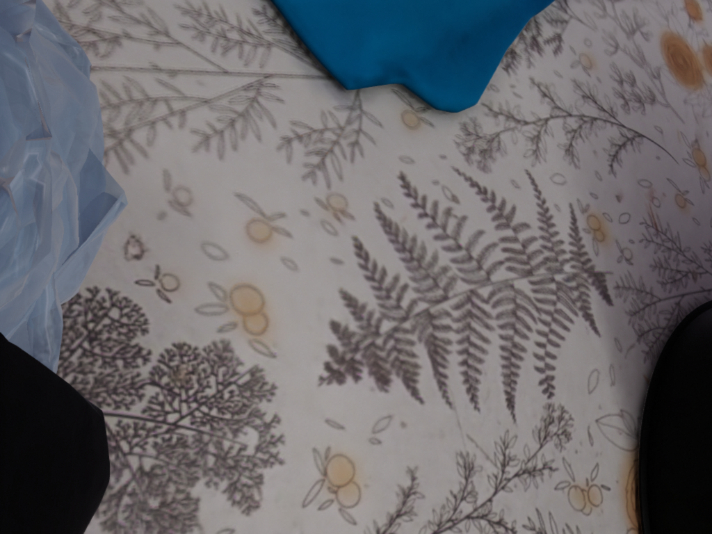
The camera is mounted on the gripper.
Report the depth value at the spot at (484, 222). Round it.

Roughly 28 centimeters from the viewpoint.

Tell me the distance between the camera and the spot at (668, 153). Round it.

Depth: 38 centimeters.

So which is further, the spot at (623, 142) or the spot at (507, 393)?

That would be the spot at (623, 142).

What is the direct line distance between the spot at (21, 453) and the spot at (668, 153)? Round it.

roughly 38 centimeters

